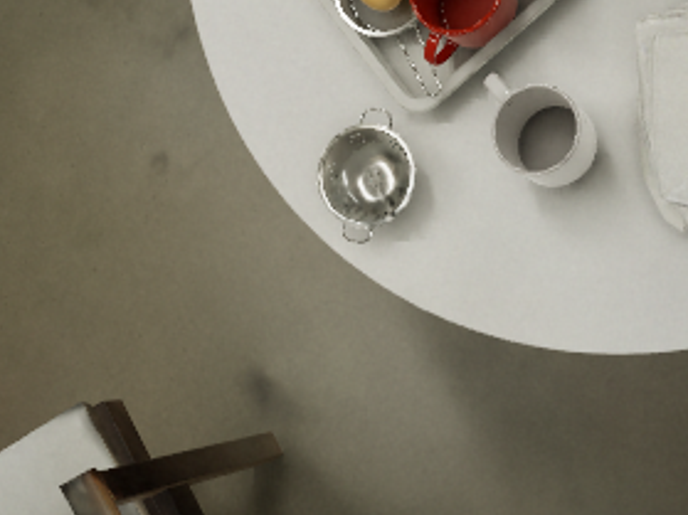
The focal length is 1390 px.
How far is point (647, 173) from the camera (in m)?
1.307
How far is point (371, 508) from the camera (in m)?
2.194
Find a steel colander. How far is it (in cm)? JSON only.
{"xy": [351, 156], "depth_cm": 138.8}
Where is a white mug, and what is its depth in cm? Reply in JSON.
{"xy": [543, 146], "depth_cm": 134.5}
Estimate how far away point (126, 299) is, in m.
2.279
